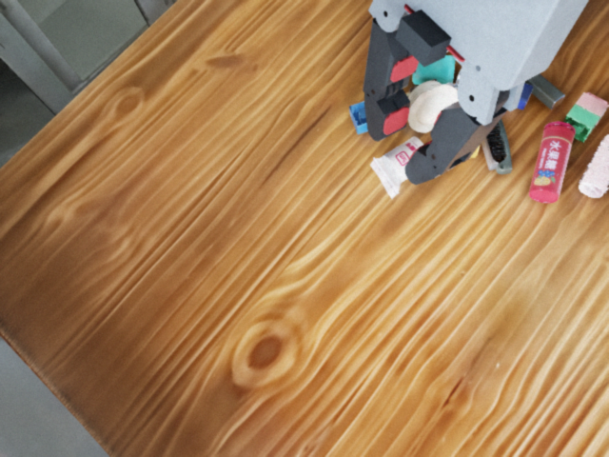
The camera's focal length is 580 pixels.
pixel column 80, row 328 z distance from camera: 69.0 centimetres
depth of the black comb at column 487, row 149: 68.6 centimetres
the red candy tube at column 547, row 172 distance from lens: 64.9 centimetres
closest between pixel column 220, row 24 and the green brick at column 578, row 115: the green brick at column 578, row 115
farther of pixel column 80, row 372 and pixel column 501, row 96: pixel column 80, row 372
